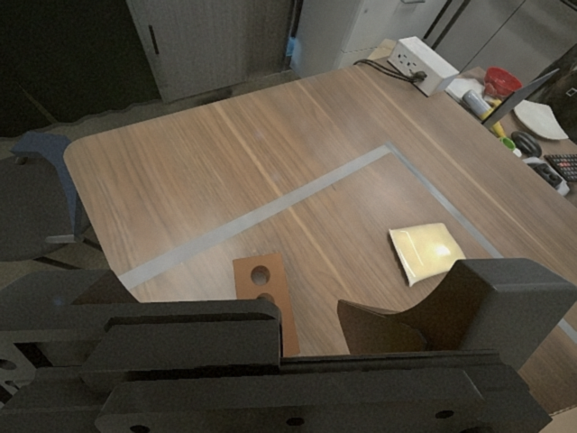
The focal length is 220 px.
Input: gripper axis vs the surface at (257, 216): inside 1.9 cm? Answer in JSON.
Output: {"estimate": false}
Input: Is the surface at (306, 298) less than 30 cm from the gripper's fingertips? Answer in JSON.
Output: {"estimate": true}
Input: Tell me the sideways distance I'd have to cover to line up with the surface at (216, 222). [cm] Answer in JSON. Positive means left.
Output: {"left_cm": 8.6}
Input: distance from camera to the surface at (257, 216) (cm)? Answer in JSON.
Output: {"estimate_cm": 30.1}
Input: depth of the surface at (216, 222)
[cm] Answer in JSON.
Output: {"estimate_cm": 28.7}
